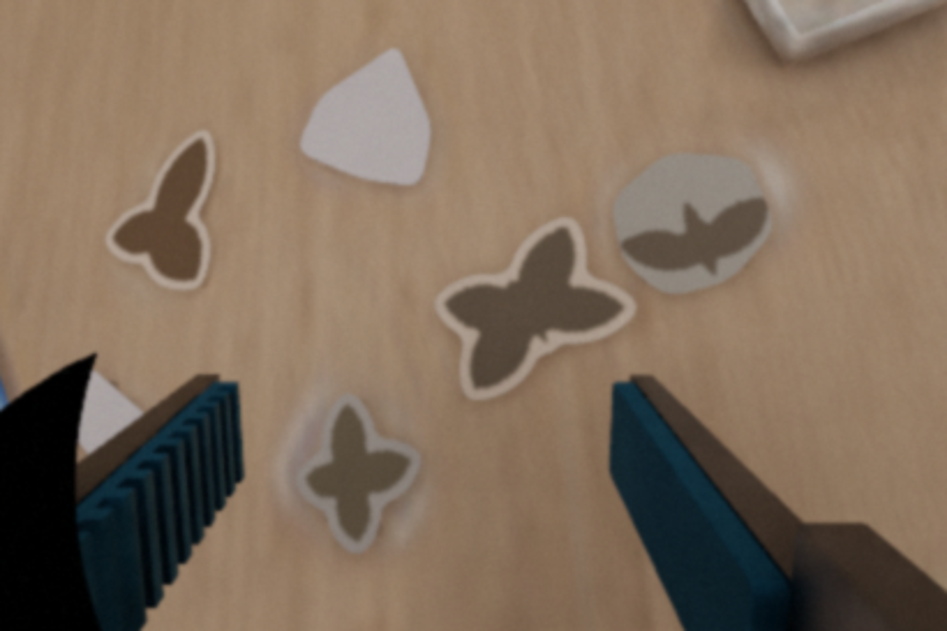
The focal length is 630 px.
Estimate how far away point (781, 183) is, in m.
0.225
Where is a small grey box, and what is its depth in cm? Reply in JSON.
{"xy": [804, 12], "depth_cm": 22.3}
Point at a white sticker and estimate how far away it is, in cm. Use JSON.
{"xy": [382, 130], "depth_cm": 27.0}
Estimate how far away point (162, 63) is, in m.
0.317
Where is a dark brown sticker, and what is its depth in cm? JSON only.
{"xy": [144, 232], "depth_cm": 28.6}
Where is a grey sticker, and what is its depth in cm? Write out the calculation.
Location: (701, 220)
Edges: (622, 254), (759, 185)
Apparent size = √((759 − 622)² + (254 − 185)²) = 153 px
Actual size ≈ 5.4 cm
Depth = focal length × actual size ÷ apparent size = 630 × 5.4 ÷ 153 = 22.2 cm
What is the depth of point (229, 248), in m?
0.275
